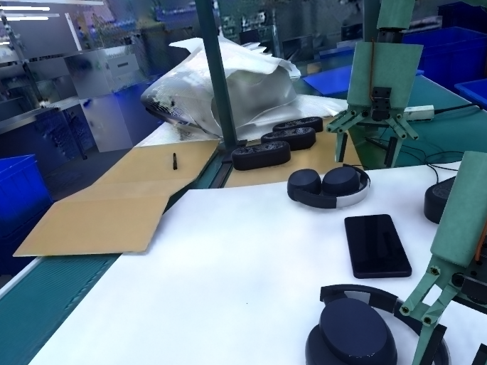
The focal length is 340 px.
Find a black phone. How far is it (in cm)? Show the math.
Pixel: (371, 254)
Edges: (349, 251), (401, 243)
Apparent size = sqrt((401 - 349)^2 + (251 - 243)^2) = 53 px
Real size ≈ 8.1 cm
Distance = focal length * real size / apparent size = 340 * 8.1 / 53 = 52.0 cm
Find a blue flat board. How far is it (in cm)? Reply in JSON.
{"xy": [340, 85], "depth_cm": 173.0}
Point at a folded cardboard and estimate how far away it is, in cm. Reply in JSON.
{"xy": [136, 180], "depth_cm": 104.0}
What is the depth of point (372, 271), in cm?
49.5
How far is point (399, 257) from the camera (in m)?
0.51
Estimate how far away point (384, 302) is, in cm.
42.2
